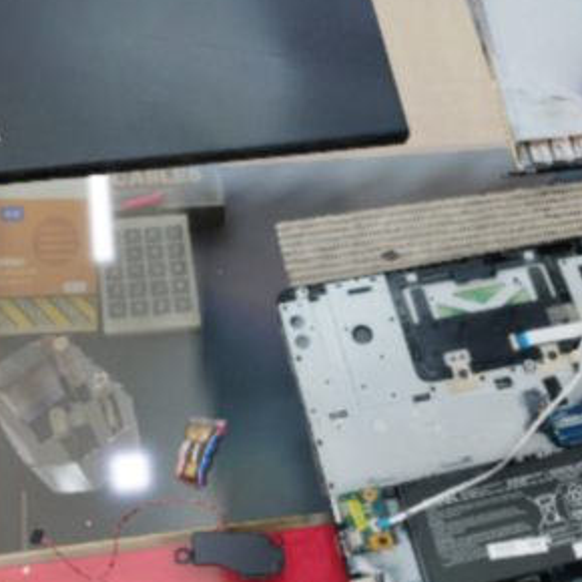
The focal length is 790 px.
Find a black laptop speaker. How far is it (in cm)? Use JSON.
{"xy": [243, 558], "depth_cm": 46.3}
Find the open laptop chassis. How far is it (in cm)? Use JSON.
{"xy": [416, 416], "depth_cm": 50.5}
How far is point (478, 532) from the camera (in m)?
0.470
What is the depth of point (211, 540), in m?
0.465
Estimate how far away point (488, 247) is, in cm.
56.4
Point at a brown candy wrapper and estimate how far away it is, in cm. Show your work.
Pixel: (191, 452)
Edge pixels: (190, 487), (207, 419)
Span in the image = sqrt((207 - 190)^2 + (487 - 419)^2) = 70 px
Real span ≈ 4.4 cm
Distance from the camera = focal length * real span / span in the image = 790 * 4.4 / 70 = 49.7 cm
